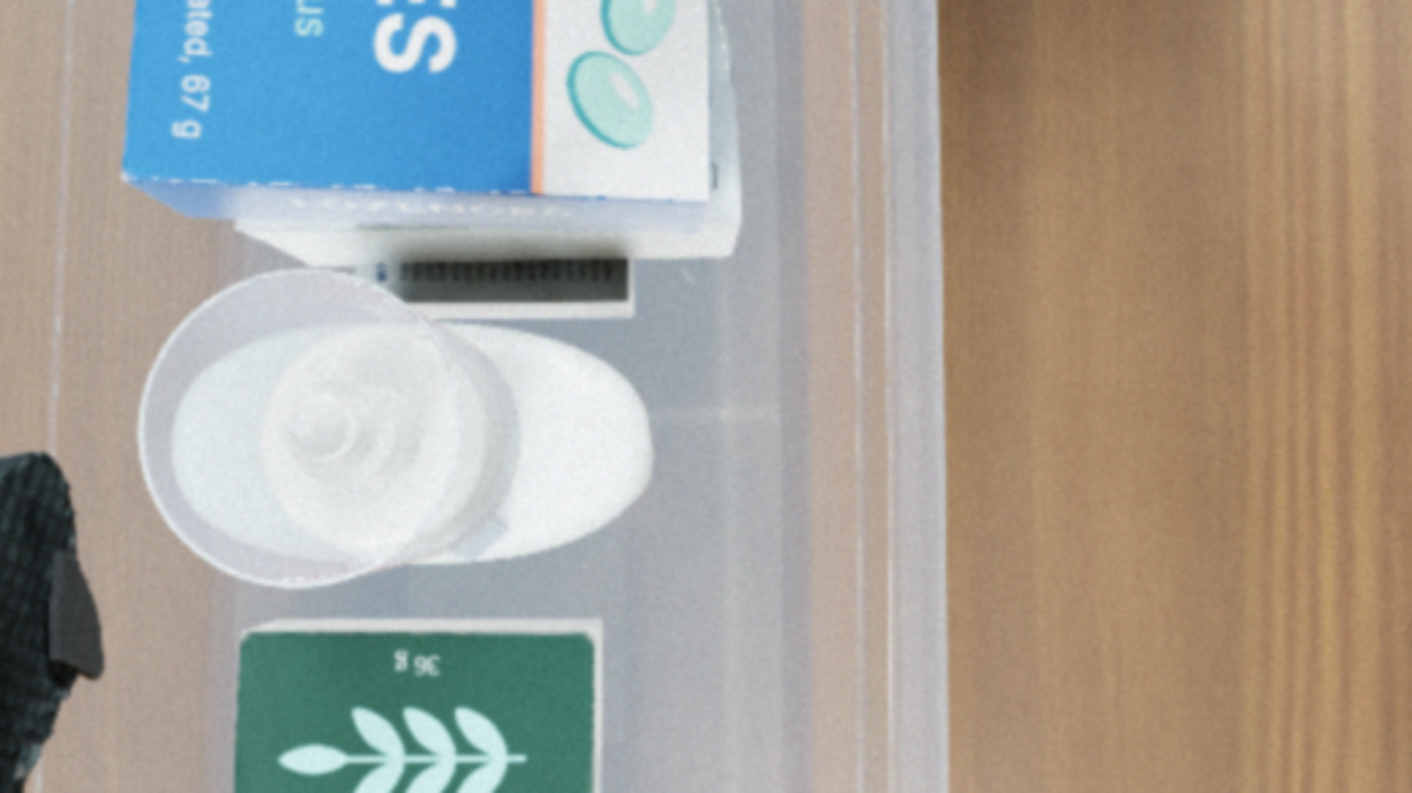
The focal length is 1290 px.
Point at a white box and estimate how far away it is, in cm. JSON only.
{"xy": [541, 290], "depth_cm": 23.8}
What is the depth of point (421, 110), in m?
0.178
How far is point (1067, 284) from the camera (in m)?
0.270
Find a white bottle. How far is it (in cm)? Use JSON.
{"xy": [579, 434], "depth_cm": 16.5}
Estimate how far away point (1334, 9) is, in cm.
27.9
